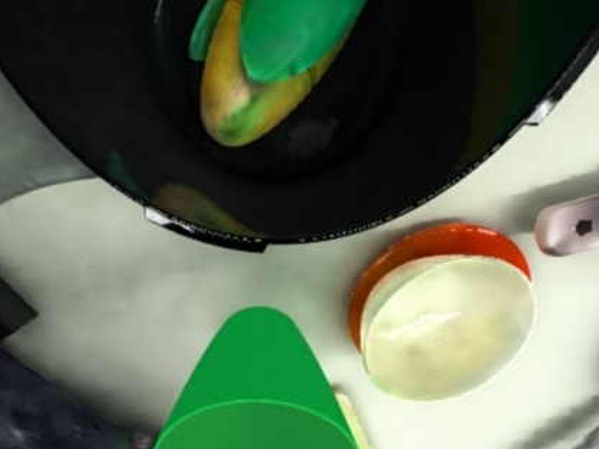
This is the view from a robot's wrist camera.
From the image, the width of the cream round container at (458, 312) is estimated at 3 inches.
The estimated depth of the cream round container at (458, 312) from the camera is 6 inches.
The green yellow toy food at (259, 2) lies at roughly 3 inches from the camera.
